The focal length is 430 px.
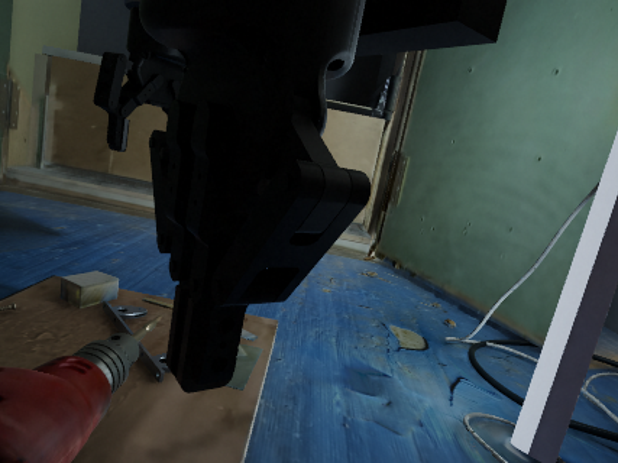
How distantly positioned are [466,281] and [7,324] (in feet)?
1.994

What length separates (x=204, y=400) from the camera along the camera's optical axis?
295 mm

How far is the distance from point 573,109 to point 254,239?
1.935 ft

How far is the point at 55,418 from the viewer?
17.5 cm

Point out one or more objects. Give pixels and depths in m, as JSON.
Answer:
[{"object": "small block", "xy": [89, 282], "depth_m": 0.398}, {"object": "grey metal bracket", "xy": [142, 311], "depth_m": 0.399}, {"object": "thick black cable", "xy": [598, 431], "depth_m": 0.383}, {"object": "long white bar", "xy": [543, 418], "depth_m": 0.346}]

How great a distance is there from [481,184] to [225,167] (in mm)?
627

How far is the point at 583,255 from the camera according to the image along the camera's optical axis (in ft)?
1.154

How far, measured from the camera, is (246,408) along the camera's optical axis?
29.6cm

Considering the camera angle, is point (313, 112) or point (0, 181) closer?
point (313, 112)

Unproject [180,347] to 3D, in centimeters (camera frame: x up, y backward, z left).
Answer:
(-4.5, -16.5, 4.9)

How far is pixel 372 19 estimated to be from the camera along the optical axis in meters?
0.180

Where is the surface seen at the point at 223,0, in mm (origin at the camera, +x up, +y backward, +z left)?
(63, -117, 23)

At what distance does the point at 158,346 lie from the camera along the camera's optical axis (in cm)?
35.3

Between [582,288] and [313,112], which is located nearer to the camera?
[313,112]

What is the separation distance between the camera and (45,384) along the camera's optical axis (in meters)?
0.185

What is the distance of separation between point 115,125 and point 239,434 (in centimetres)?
36.8

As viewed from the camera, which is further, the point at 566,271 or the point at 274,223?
the point at 566,271

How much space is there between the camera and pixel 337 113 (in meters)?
0.986
